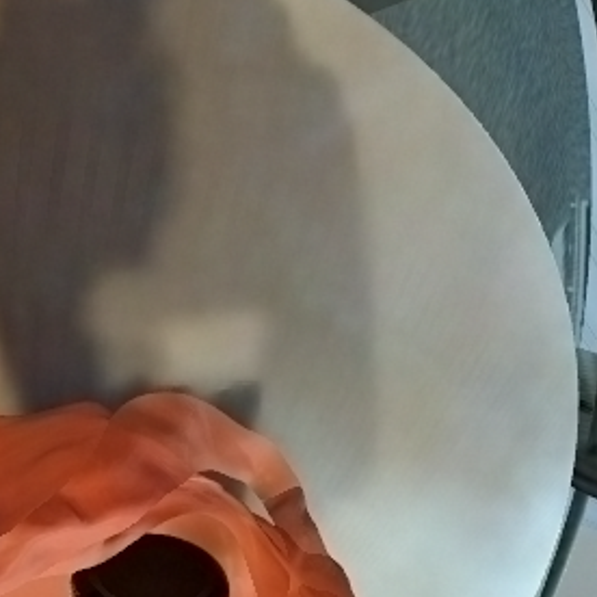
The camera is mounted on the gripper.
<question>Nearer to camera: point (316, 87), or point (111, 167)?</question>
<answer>Point (111, 167).</answer>
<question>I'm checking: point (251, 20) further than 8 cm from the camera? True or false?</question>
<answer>True.</answer>
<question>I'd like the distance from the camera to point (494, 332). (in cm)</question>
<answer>Roughly 26.1 cm.</answer>
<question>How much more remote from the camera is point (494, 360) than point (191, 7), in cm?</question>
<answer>Roughly 12.7 cm.</answer>
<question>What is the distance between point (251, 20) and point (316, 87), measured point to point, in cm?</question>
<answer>Roughly 3.3 cm.</answer>
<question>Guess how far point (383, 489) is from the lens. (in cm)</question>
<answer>Roughly 23.3 cm.</answer>
